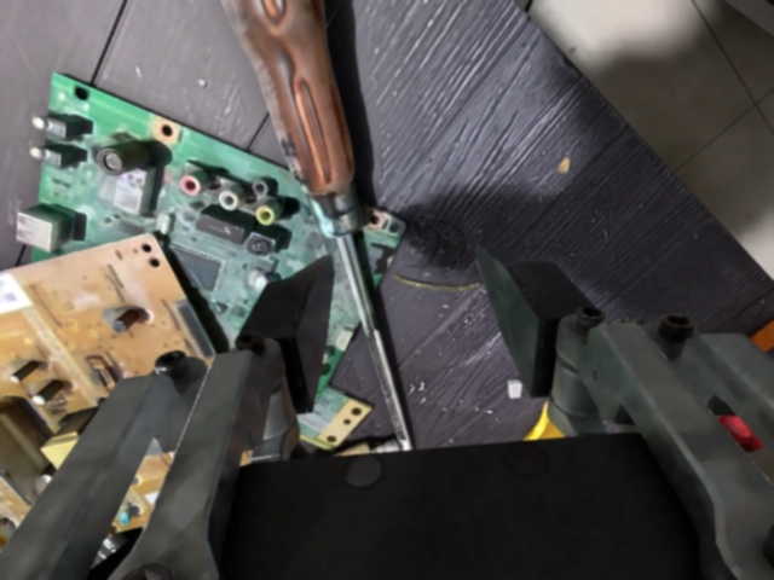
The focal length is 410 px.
| jaws-to-long screwdriver at (x=288, y=52) translation | Left: 3.7 centimetres, up: 6.1 centimetres, forward: 2.3 centimetres |
| point (x=1, y=482) from gripper fingertips | 27.1 centimetres |
| TCP correction for point (x=486, y=431) | Right: 5.7 centimetres, down: 14.2 centimetres |
| tool tip to point (x=342, y=337) | 8.2 centimetres |
